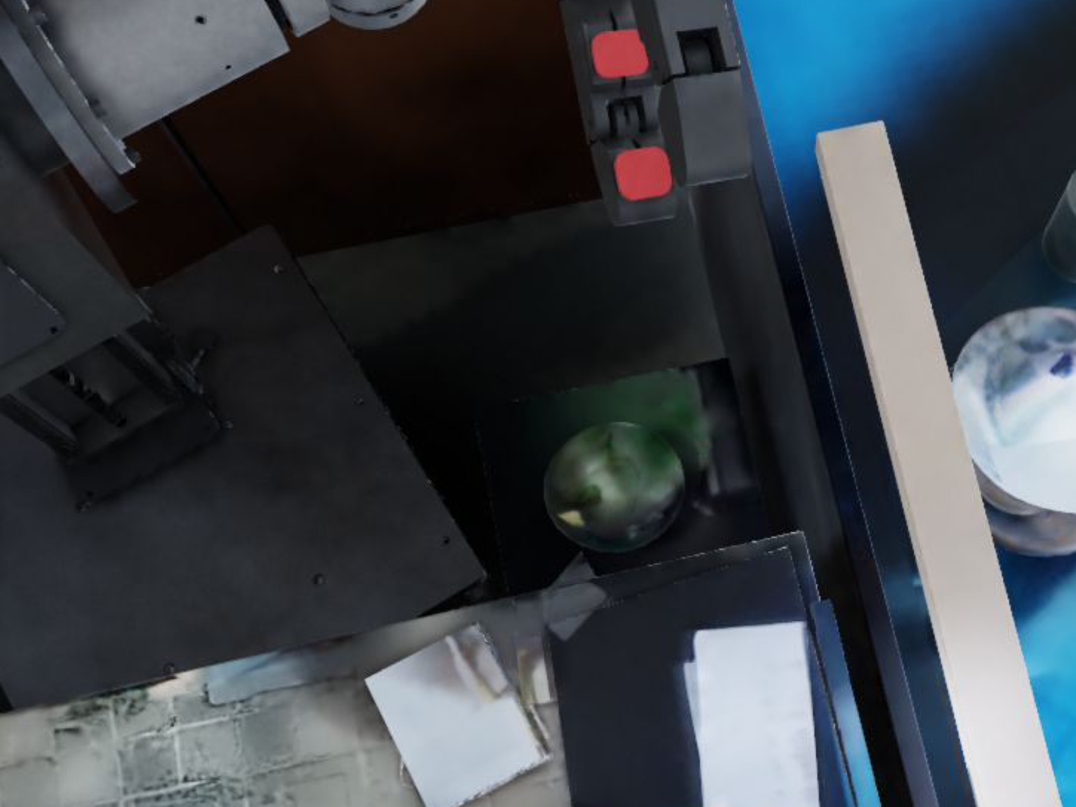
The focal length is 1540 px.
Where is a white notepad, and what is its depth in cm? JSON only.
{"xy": [457, 700], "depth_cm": 128.2}
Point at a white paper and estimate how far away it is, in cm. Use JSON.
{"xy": [745, 763], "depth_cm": 127.9}
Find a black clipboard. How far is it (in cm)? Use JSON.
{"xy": [641, 748], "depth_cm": 128.2}
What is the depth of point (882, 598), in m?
1.443
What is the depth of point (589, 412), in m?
1.757
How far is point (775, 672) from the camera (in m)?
1.301
